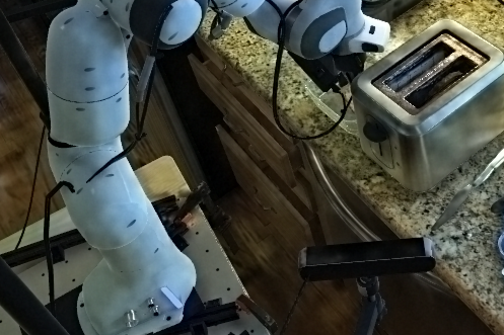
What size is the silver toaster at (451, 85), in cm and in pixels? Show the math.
True size ≈ 32.0 cm
Edge pixels: (366, 154), (500, 47)
Size in the image = √((500 - 366)² + (154 - 47)²) = 171 px
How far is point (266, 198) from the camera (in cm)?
221.7
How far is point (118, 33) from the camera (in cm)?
100.5
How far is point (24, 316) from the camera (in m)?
0.79
